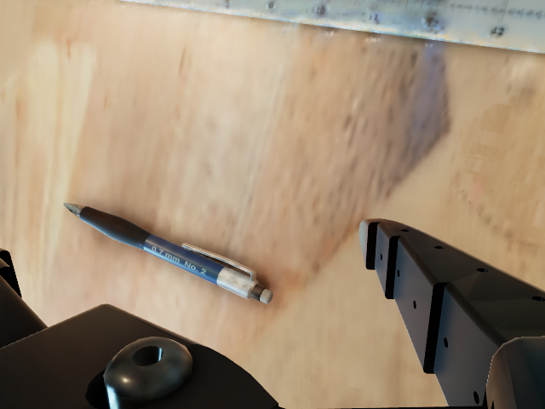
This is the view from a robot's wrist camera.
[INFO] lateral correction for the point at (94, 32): 0.11 metres to the left
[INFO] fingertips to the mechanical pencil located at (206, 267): 0.12 metres
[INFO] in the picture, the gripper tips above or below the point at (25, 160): below
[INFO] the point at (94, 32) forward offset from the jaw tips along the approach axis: 0.18 metres
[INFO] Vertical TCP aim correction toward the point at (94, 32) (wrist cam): up
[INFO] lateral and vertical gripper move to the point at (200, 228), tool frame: 0.04 metres to the left / 0.05 metres down
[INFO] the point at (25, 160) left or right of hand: left
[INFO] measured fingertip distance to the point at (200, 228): 0.13 metres
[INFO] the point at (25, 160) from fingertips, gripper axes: 0.16 metres to the left / 0.03 metres down / 0.18 metres forward
